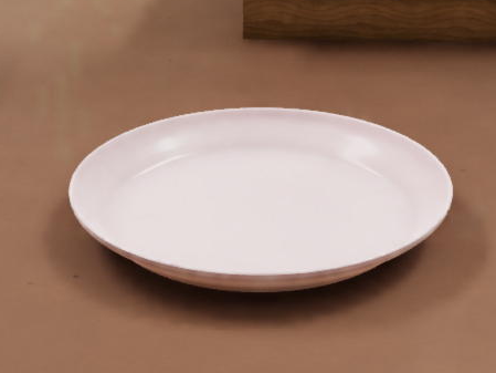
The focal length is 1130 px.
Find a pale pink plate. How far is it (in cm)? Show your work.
Position in the image: (254, 186)
Opposite edges: (69, 199), (451, 199)
Span in pixels = 451 - 69 = 382 px
Physical span: about 18.9 cm
Distance = focal length * physical span / span in pixels = 1130 * 18.9 / 382 = 55.9 cm
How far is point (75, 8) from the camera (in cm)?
92.1
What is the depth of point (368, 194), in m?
0.59
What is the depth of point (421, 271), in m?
0.53
